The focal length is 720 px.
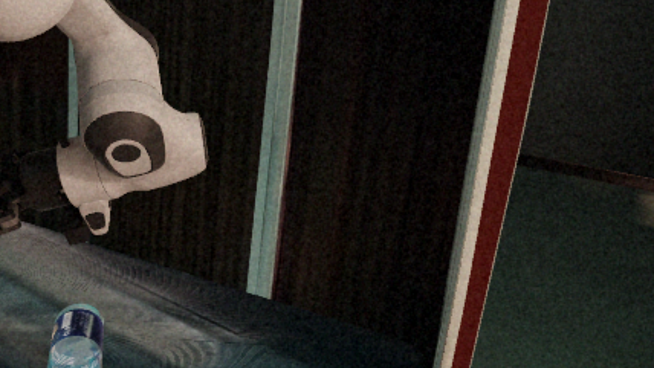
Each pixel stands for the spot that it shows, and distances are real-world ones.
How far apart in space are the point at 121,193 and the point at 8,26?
32.3 centimetres

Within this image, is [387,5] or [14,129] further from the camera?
[14,129]

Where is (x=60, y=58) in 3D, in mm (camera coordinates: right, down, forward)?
(-649, -305, 1713)

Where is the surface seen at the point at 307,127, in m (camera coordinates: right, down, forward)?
(-0.036, -0.108, 1.360)

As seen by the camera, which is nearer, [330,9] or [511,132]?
[511,132]

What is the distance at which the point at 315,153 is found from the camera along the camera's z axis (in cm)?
138.0

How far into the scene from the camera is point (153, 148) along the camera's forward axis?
802 mm

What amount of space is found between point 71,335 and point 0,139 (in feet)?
3.29

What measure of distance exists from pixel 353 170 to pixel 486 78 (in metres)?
0.61

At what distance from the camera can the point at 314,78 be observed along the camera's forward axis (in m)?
1.33

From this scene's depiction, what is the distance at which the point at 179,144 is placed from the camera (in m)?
0.84

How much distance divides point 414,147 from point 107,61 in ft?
2.38

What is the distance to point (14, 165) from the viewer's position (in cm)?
90.5

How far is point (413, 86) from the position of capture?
1.34 m

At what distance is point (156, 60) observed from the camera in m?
0.86

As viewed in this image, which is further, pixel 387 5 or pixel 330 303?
pixel 330 303

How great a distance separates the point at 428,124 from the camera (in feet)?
4.50
